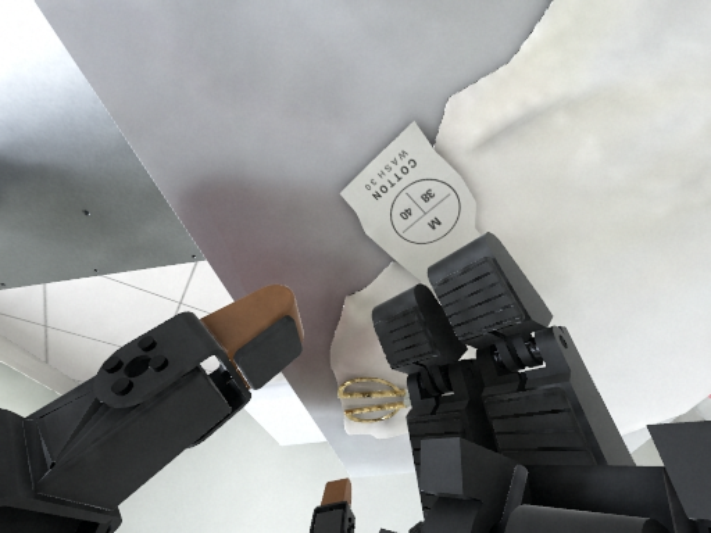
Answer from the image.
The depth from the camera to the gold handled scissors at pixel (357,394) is 377 mm.
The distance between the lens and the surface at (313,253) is 239 mm.
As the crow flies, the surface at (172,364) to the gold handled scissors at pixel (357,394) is 342 mm.
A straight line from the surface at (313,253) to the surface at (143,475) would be 177 mm long.
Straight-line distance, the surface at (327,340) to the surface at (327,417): 199 mm.
